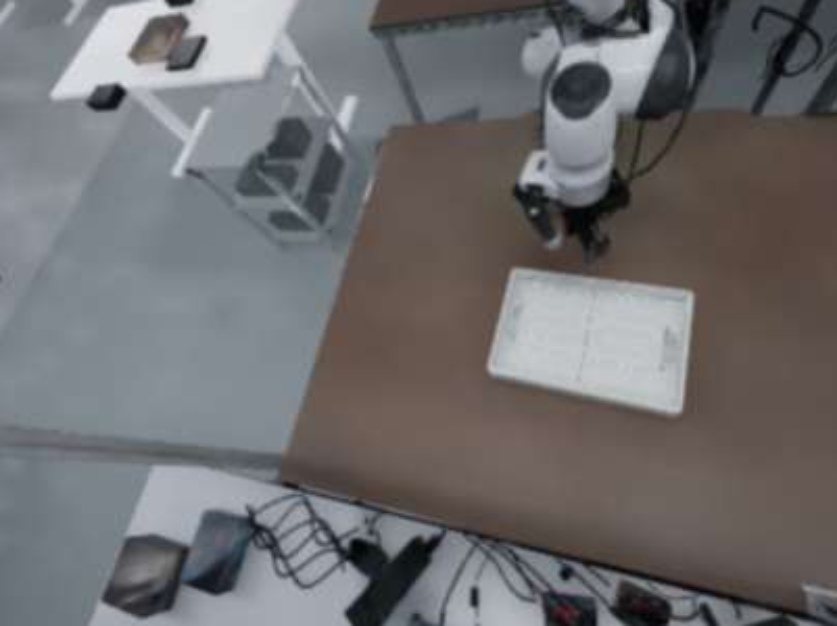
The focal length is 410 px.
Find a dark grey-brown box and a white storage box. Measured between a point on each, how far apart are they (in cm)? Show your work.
Dark grey-brown box: at (149, 570), depth ≈ 98.5 cm
White storage box: at (587, 341), depth ≈ 97.5 cm
Gap in the image plane ≈ 117.6 cm
Depth gap = 98.5 − 97.5 = 1.0 cm
Distance = √(gap in the image plane² + depth gap²) = √(117.6² + 1.0²) = 117.6 cm
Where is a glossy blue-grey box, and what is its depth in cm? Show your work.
Location: (211, 562)
Opposite edges: (192, 543), (243, 560)
Size in the image = √((243 − 192)² + (560 − 543)²) = 54 px
True size ≈ 13.1 cm
Depth = focal length × true size ÷ size in the image = 410 × 13.1 ÷ 54 = 99.5 cm
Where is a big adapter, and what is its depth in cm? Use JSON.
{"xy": [395, 585], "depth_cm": 86.4}
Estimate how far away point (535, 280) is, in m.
1.066
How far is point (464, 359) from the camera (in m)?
1.069
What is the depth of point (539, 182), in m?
0.618
